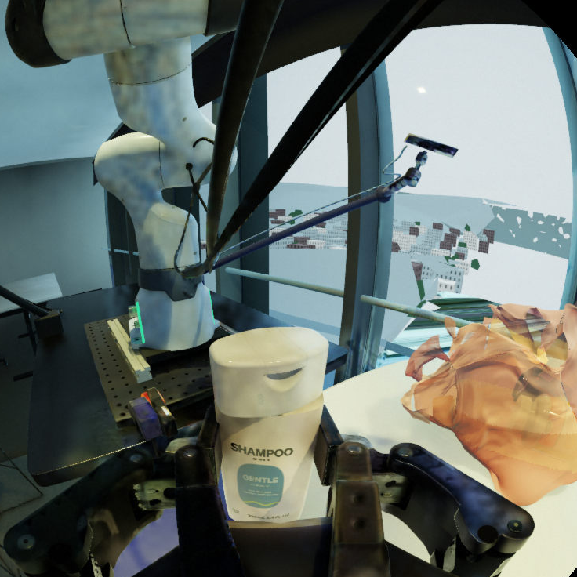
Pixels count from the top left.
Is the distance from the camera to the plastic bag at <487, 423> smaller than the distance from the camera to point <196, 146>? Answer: yep
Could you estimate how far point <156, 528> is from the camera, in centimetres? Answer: Its depth is about 12.4 centimetres.
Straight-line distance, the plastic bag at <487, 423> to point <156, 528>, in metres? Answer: About 0.250 metres, straight-line.
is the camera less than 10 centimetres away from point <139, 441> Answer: nope
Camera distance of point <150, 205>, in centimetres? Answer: Close to 39.8 centimetres.
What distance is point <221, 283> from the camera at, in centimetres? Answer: The depth is 186.0 centimetres.
